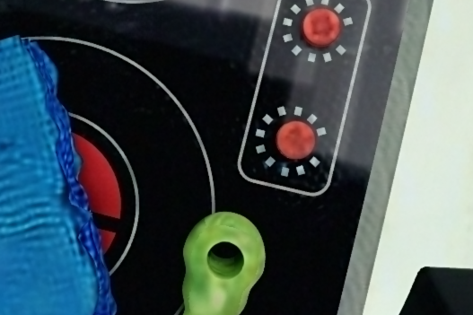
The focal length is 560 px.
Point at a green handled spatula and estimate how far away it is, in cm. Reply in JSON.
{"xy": [213, 285], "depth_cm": 15.0}
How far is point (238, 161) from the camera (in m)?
0.175
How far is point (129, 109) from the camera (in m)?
0.177
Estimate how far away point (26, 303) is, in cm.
16.4
